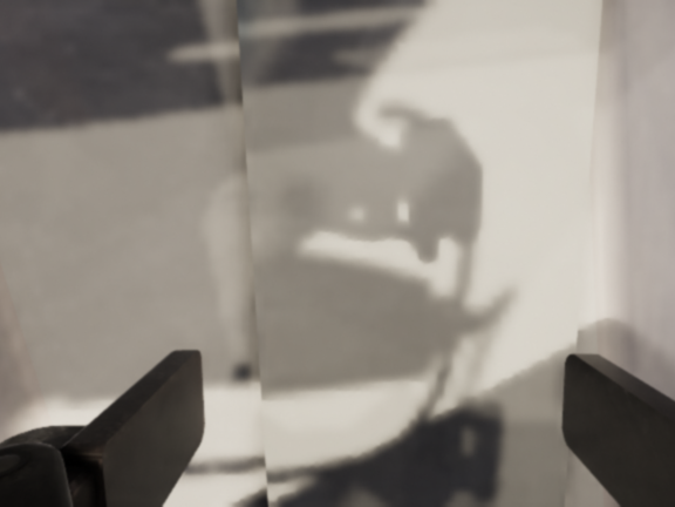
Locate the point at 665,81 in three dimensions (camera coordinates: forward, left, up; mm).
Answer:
(157, -127, 66)

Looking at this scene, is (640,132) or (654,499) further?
(640,132)

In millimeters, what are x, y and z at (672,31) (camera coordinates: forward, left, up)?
(151, -124, 83)

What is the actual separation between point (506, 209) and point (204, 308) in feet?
0.449

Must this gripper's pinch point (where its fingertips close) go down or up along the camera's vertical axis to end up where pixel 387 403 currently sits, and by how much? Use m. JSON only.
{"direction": "down", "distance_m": 0.037}

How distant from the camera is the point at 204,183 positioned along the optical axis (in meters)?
0.166

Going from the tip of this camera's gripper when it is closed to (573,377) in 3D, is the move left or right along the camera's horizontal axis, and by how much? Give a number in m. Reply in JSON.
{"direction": "right", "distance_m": 0.040}

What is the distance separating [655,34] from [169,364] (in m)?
0.203

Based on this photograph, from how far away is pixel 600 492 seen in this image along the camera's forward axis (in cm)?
22.2

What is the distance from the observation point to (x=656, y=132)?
0.539ft

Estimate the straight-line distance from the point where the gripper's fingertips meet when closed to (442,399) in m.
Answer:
0.100

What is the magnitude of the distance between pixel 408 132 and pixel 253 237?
0.247 ft

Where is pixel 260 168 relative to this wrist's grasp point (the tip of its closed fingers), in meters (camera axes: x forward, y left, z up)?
(0.055, 0.040, 0.063)

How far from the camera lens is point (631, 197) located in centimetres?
18.1

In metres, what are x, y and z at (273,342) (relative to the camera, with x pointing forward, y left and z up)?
(0.172, 0.027, -0.037)

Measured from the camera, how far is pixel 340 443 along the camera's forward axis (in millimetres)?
185

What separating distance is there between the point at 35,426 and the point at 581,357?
0.641 feet

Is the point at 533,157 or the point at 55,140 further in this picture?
the point at 533,157

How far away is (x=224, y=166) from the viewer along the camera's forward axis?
0.546 feet

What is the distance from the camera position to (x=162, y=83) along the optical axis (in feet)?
0.517

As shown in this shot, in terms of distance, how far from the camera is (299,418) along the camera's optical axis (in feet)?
0.591

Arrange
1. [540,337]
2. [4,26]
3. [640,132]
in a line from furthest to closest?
[540,337], [640,132], [4,26]

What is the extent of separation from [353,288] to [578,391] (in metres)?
0.099

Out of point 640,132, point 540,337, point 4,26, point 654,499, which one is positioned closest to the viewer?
point 654,499

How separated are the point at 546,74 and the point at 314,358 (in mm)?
155

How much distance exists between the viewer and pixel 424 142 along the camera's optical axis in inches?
6.66

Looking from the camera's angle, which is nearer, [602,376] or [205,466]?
[602,376]
